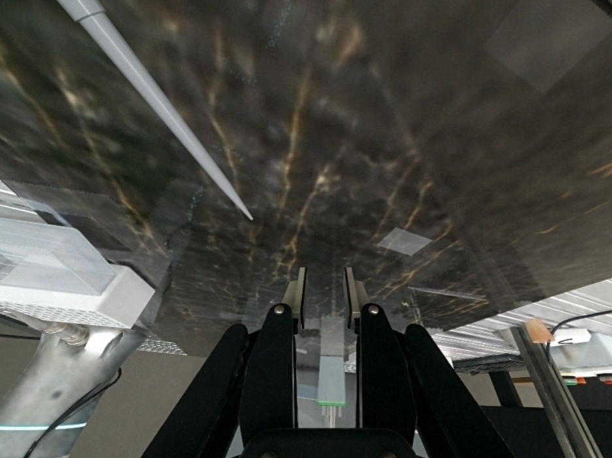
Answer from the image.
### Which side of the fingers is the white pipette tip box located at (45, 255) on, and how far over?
31.0 cm to the left.

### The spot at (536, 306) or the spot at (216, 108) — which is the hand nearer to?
The spot at (216, 108).

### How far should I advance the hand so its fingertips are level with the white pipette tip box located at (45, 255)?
7.2 cm.

